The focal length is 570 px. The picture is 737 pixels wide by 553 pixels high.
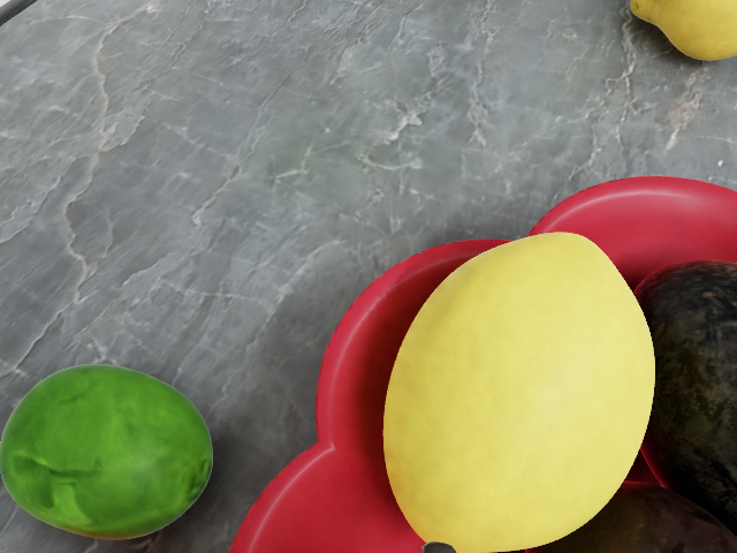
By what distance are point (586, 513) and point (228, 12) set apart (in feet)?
0.969

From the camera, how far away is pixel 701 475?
144 millimetres

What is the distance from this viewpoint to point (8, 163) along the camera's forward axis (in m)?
0.271

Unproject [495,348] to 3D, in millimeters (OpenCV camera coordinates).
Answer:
(28, 16, 126)

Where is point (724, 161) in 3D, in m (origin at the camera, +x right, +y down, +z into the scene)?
(0.156, -0.050, 0.247)

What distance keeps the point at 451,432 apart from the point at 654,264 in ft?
0.358

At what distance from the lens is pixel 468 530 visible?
0.433ft

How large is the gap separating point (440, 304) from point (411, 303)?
0.111ft

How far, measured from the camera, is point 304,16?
30.4cm

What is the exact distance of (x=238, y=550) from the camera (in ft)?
0.471

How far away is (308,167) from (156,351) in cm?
10.4

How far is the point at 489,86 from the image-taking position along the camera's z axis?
27.4 centimetres

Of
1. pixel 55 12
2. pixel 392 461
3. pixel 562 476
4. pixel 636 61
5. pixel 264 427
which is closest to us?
pixel 562 476

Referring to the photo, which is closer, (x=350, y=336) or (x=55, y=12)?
(x=350, y=336)

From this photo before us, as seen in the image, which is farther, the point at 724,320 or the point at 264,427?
the point at 264,427

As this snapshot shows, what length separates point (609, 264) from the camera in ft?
0.467

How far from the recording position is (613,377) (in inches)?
4.91
